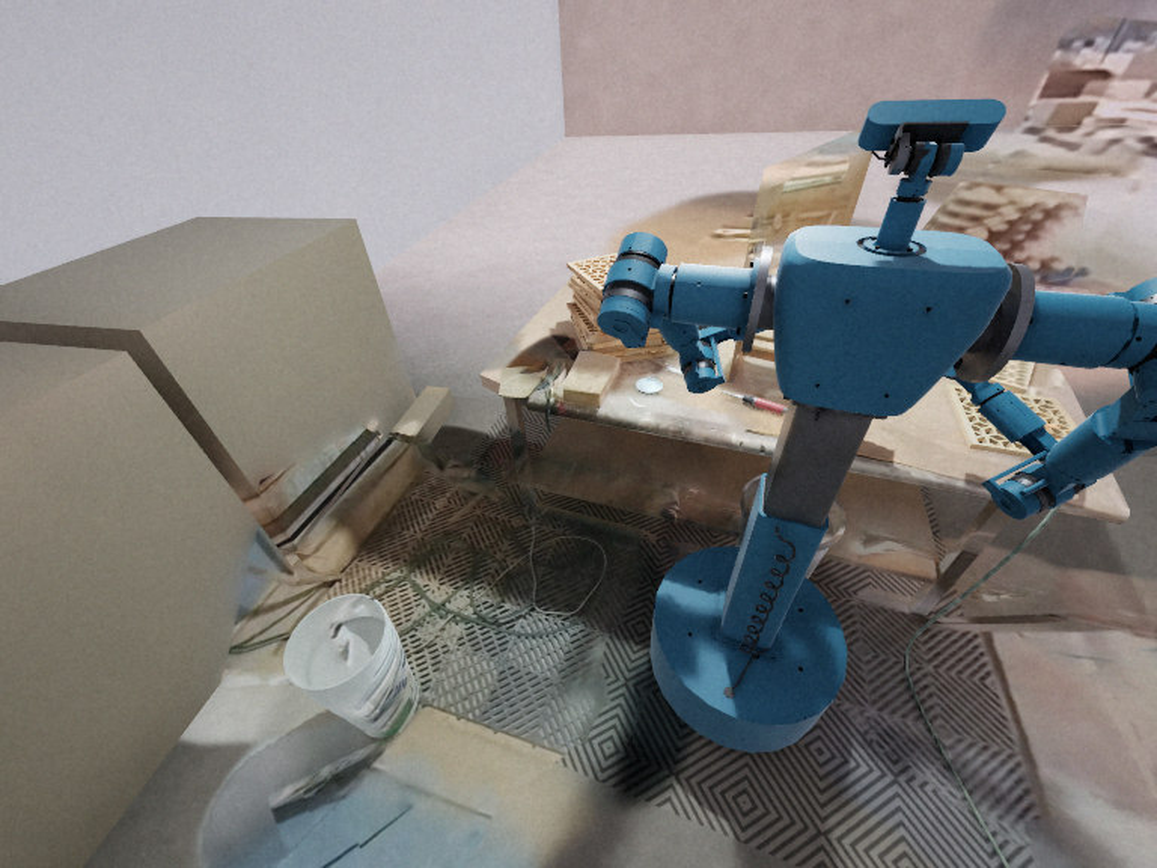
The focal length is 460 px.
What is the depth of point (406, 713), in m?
1.448
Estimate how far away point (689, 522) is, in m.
1.784
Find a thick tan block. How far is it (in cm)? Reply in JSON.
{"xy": [591, 389], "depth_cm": 141.6}
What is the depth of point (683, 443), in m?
2.119
